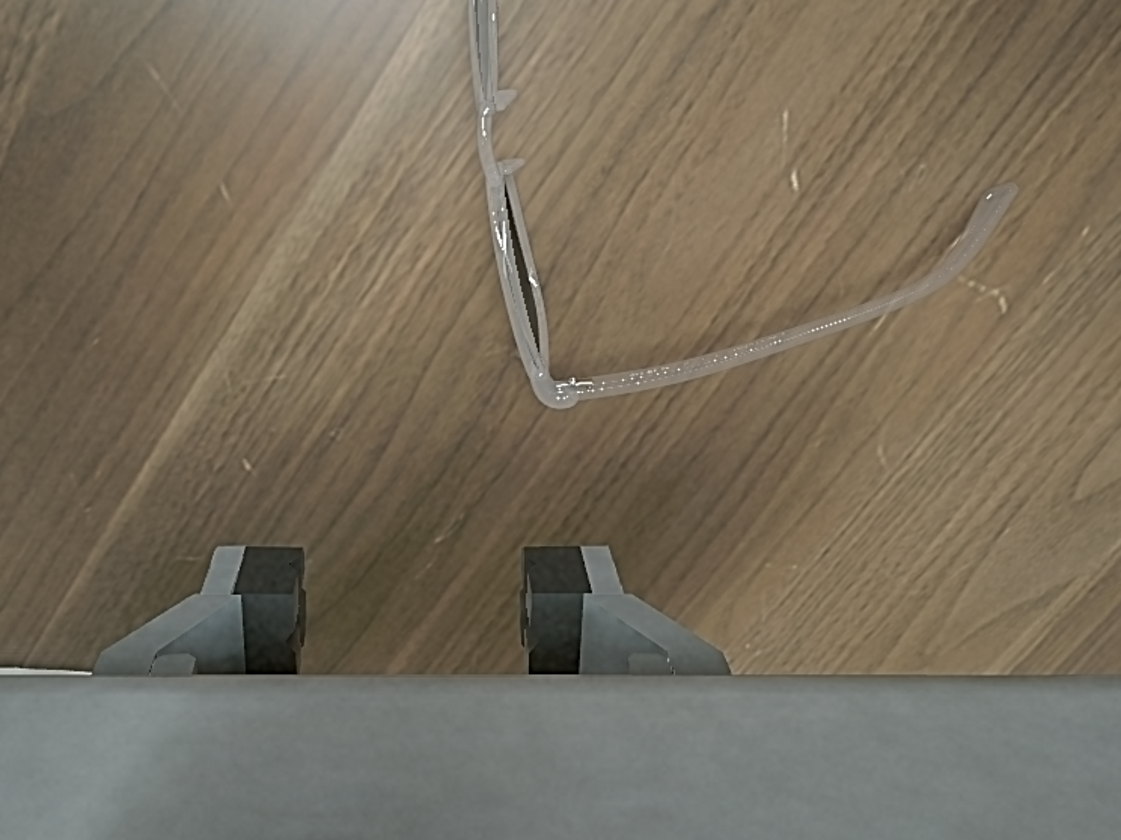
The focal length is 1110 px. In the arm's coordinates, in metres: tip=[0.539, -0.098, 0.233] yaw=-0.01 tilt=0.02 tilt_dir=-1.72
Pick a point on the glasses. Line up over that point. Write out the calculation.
Glasses: pixel (482, 5)
Spot straight below the gripper: (416, 293)
Error right in the image ≈ 0.016 m
Error up in the image ≈ 0.087 m
Image right, in the arm's axes = (cos(yaw), sin(yaw)) = (cos(-0.01), sin(-0.01)) = (1.000, -0.010)
Image up, in the arm's axes = (-sin(yaw), cos(yaw)) = (0.010, 1.000)
Move = error right · image right + error up · image up = 0.016 · (1.000, -0.010) + 0.087 · (0.010, 1.000) = (0.017, 0.087) m
Goal = tip + move = (0.539, -0.098) + (0.017, 0.087) = (0.556, -0.011) m
Distance to move = √(0.017² + 0.087²) = 0.089 m
Lined up to begin with (within 0.02 m)? 0.089 ≥ 0.02, so no
